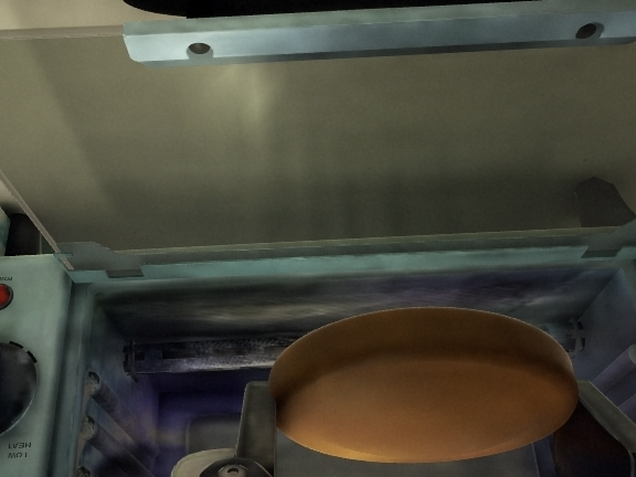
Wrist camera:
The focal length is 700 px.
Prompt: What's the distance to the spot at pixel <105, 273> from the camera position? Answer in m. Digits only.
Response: 0.290

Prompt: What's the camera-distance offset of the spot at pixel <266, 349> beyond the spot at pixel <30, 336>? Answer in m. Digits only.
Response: 0.088

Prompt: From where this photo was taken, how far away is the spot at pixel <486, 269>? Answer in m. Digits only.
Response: 0.312

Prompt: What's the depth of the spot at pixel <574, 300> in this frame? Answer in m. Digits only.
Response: 0.354

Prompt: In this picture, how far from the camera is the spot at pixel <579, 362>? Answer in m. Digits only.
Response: 0.378

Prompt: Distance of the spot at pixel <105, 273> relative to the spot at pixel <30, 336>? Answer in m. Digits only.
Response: 0.038

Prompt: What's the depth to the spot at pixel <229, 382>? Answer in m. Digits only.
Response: 0.437

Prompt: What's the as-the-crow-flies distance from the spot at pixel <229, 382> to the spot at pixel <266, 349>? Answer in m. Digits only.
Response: 0.080

